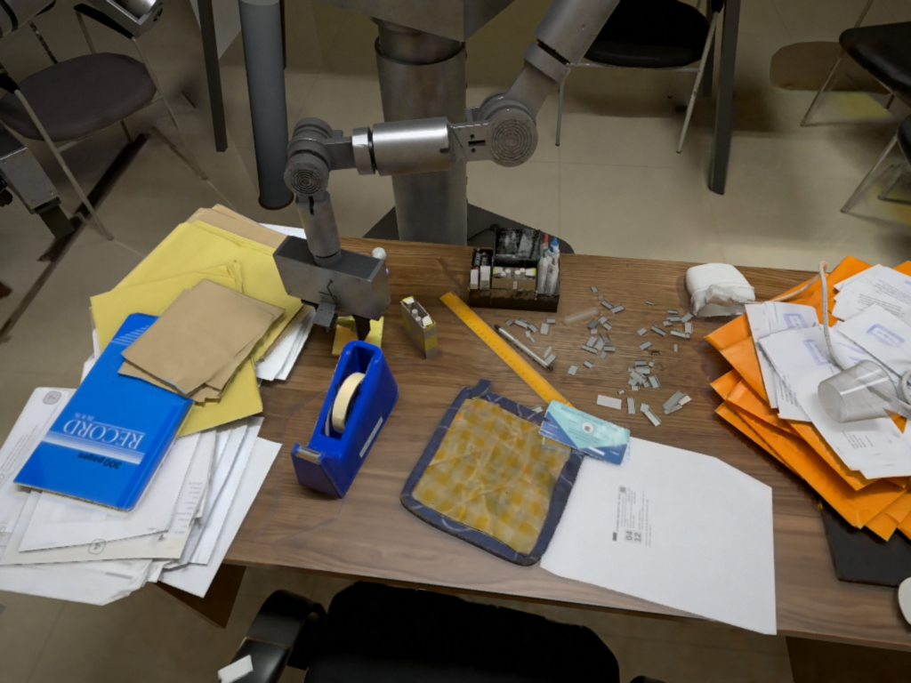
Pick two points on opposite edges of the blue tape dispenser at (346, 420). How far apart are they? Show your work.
Real span ~ 20.7 cm
Edges: (311, 488), (382, 351)
Apparent span = sqrt((382 - 311)**2 + (488 - 351)**2) = 154 px
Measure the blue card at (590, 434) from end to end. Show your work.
Real span ~ 12.2 cm
Edges: (544, 416), (626, 449)
Apparent span = sqrt((626 - 544)**2 + (449 - 416)**2) = 88 px
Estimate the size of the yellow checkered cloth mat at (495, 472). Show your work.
Real span ~ 20.7 cm
Edges: (431, 436), (562, 511)
Apparent span = sqrt((562 - 431)**2 + (511 - 436)**2) = 151 px
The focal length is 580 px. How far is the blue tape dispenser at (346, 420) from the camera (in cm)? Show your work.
Distance = focal length * real span / apparent span = 580 * 20.7 / 154 = 78.0 cm
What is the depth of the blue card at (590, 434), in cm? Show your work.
Distance = focal length * real span / apparent span = 580 * 12.2 / 88 = 80.4 cm
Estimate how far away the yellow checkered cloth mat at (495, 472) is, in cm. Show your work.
Distance = focal length * real span / apparent span = 580 * 20.7 / 151 = 79.5 cm
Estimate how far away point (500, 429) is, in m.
0.833
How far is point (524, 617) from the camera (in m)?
0.985
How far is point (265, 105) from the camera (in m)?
1.993
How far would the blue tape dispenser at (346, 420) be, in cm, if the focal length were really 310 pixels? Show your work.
Distance = focal length * real span / apparent span = 310 * 20.7 / 154 = 41.7 cm
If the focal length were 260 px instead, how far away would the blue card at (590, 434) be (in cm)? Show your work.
Distance = focal length * real span / apparent span = 260 * 12.2 / 88 = 36.0 cm
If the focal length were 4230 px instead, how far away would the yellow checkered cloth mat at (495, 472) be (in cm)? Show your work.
Distance = focal length * real span / apparent span = 4230 * 20.7 / 151 = 579.9 cm
